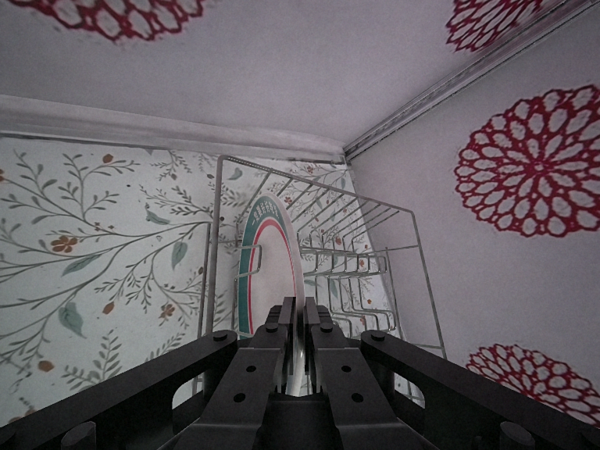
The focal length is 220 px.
Check: the metal wire dish rack located at (213,233) nearer than 20 cm to camera? yes
pixel (491,79) vs pixel (75,407), which is further away pixel (491,79)
Estimate depth: pixel (508,333). I need it in centimeters. approx. 37.4 cm
Give the depth of pixel (559,290) relative to the camera. I need it in centimeters. approx. 32.4 cm
From the camera, how far is pixel (454,71) in centimeters? approx. 35.3 cm
What's the distance from my viewpoint to pixel (548,284) in centimeters? approx. 33.1 cm
how far is it pixel (491,79) to the metal wire dish rack located at (213,233)
I need it in centimeters. approx. 47.7 cm
Measure the straight-line distance from pixel (559,290) to pixel (548,284). I need it in centimeters. approx. 1.2 cm
